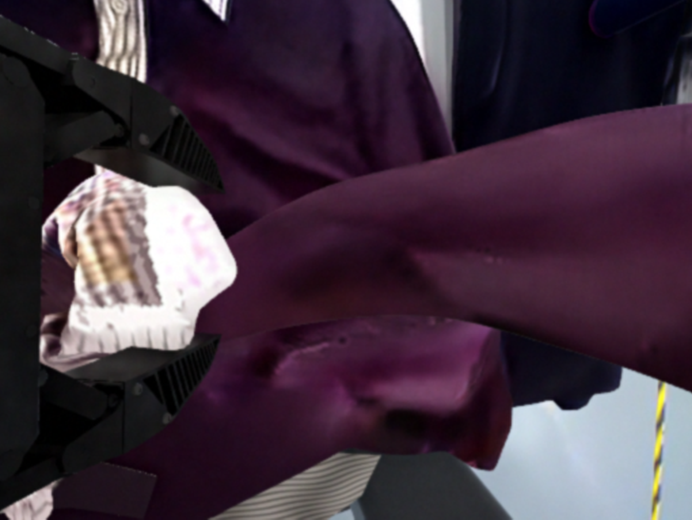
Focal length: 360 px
[INFO] lens-to-spot at (422,507) distance (m): 0.48
[INFO] the spot at (495,285) depth (m): 0.21
[INFO] the spot at (508,0) distance from lens (m): 0.32
[INFO] the spot at (485,365) camera depth (m): 0.39
[INFO] distance from camera to the spot at (136,136) (m): 0.11
[INFO] Distance (the spot at (508,0), the spot at (495,285)) (m): 0.28
[INFO] dist the spot at (418,240) to the spot at (422,507) (m): 0.43
